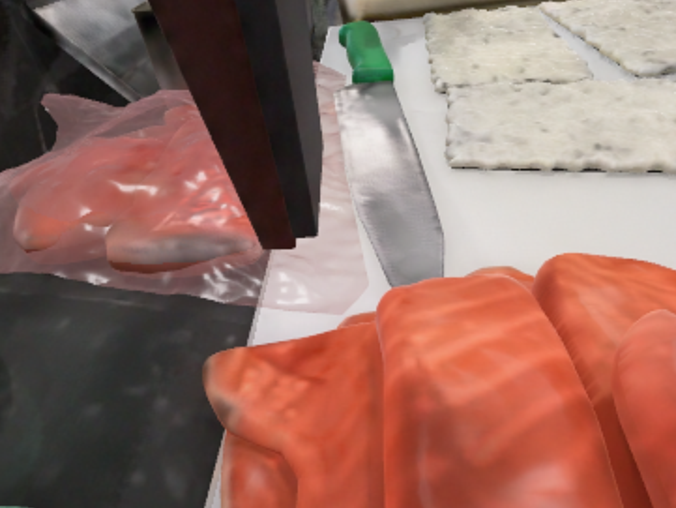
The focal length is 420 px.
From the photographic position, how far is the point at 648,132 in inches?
9.73

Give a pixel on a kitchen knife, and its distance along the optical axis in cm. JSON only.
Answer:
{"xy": [382, 158], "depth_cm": 25.4}

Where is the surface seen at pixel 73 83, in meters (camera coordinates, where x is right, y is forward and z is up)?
(-0.236, 0.361, 0.151)

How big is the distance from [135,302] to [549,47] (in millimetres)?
364

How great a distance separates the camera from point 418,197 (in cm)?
22.5

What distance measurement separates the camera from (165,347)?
176 mm

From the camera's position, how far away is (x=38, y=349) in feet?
0.59

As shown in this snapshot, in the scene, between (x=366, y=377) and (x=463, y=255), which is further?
(x=463, y=255)

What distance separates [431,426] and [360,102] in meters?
0.27

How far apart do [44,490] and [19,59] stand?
0.32m

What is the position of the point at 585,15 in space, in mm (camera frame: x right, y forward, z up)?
(222, 400, 216)

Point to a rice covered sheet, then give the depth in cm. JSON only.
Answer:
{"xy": [517, 141], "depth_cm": 25.1}

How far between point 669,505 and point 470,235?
5.54 inches

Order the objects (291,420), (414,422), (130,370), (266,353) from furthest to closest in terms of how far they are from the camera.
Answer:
(130,370) → (266,353) → (291,420) → (414,422)

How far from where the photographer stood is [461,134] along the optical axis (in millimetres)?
264

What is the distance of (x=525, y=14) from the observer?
1.389 feet

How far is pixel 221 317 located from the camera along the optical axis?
0.612 ft

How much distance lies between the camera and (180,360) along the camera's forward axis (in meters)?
0.17

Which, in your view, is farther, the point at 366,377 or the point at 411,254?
the point at 411,254
